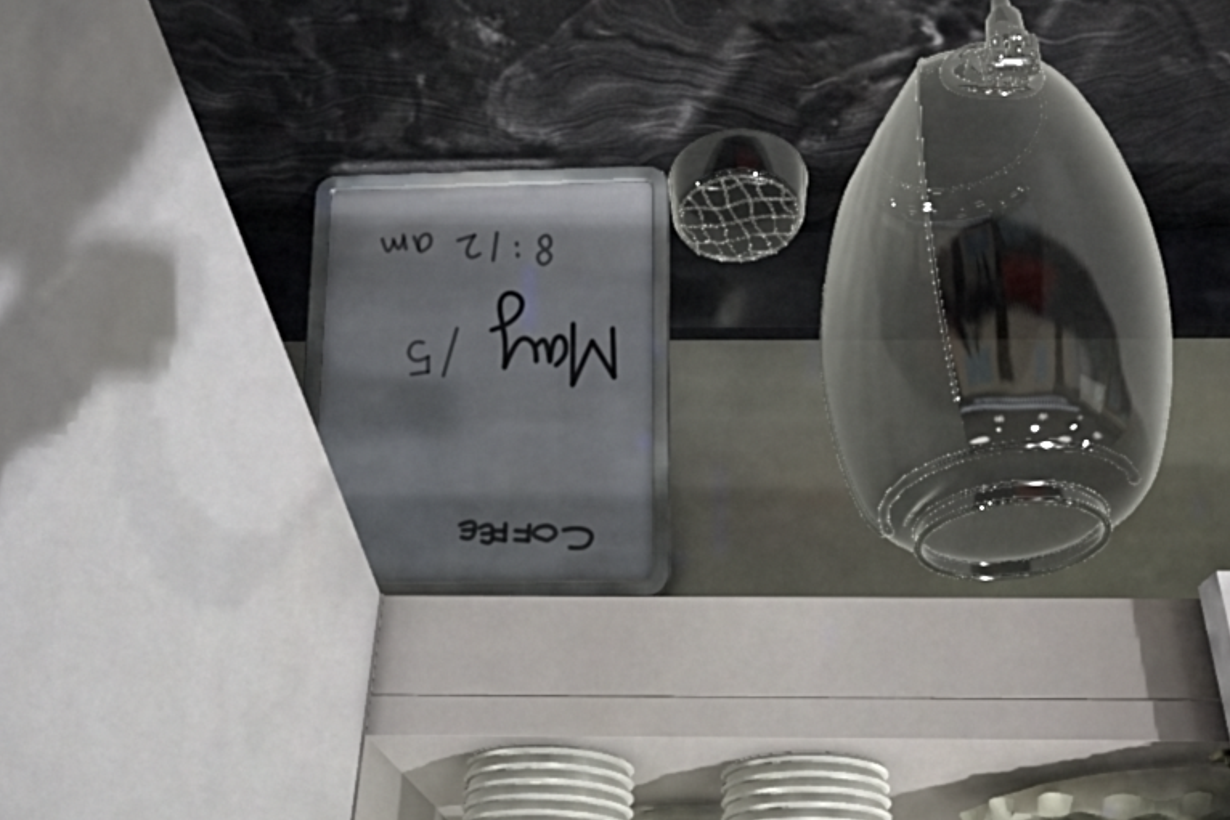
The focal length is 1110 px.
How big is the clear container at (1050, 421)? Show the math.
Real size ~ 36.2 cm
Edges: (974, 43), (1012, 579)
Apparent size = sqrt((1012 - 974)**2 + (579 - 43)**2) = 537 px
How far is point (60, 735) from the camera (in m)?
0.208
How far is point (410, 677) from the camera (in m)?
0.511
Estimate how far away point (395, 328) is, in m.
0.886
